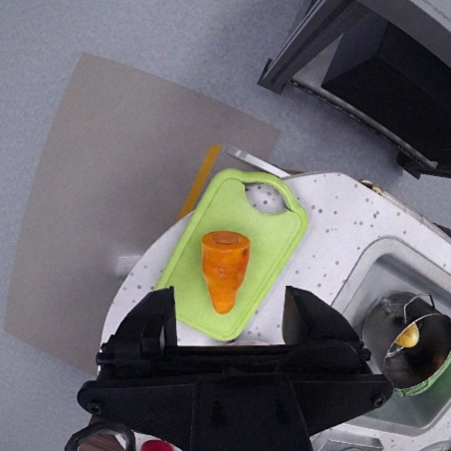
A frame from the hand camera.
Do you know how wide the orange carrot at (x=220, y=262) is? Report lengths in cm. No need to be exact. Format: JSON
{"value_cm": 3}
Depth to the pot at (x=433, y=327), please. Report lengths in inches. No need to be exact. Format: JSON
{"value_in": 12}
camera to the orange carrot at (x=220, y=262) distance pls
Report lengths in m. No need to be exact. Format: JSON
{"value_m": 0.20}
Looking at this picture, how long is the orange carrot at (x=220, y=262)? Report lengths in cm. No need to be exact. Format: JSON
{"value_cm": 6}
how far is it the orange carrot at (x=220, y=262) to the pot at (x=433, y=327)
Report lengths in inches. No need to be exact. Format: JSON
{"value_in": 11}
